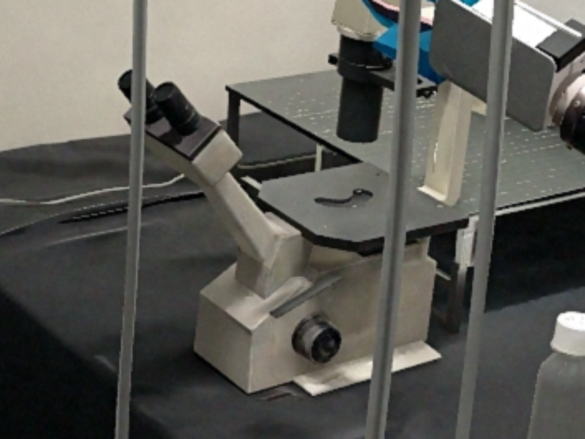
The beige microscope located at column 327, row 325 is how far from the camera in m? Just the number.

1.49

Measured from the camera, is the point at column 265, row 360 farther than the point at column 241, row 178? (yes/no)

no

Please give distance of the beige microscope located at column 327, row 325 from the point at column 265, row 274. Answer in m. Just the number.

0.08

